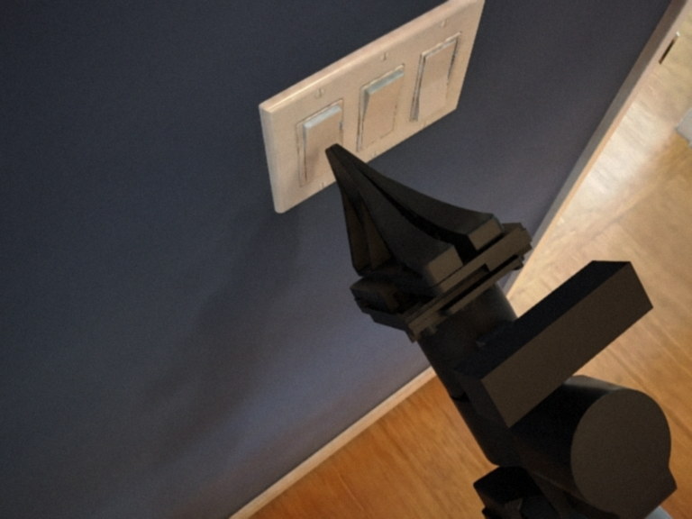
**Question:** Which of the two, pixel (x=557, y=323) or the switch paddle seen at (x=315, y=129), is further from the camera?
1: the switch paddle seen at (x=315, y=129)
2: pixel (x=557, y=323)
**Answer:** 1

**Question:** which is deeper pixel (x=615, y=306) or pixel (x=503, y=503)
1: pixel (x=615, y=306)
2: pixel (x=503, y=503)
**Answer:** 2

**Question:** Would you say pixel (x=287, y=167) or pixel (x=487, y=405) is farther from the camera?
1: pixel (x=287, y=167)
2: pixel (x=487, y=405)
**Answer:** 1

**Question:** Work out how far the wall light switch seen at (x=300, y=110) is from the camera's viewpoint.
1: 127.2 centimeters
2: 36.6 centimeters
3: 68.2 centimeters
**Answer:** 2

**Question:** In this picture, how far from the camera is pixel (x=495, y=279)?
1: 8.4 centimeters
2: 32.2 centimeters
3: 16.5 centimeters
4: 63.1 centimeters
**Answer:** 2

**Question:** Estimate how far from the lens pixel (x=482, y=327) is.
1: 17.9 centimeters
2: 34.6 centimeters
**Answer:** 2

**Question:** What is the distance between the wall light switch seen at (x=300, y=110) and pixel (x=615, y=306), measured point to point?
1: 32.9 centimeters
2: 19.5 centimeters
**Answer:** 2

